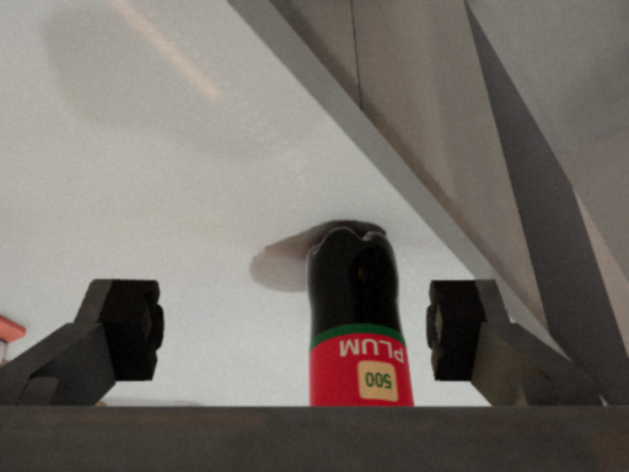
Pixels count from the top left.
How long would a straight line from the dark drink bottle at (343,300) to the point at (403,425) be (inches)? 12.7in
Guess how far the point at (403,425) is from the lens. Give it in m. 0.113m
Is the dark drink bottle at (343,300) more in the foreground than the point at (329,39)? yep
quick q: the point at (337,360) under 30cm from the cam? nope
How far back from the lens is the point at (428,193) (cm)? 51.1cm
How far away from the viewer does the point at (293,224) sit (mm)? 477mm
